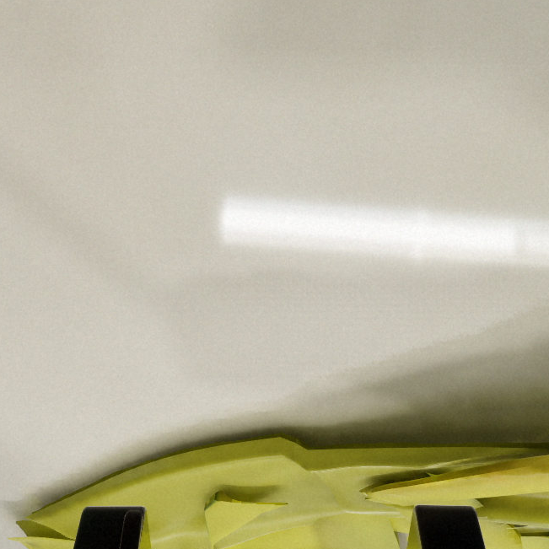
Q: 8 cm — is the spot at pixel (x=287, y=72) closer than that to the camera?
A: no
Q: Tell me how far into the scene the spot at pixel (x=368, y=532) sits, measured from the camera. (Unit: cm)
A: Maybe 22 cm.
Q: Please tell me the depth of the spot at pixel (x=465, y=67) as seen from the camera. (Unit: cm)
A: Approximately 11 cm.
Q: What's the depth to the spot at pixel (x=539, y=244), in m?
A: About 0.14 m.
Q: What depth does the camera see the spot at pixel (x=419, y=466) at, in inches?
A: Roughly 7 in.
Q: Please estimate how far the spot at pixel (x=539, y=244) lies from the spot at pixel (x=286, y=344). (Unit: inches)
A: Estimated: 2 in.
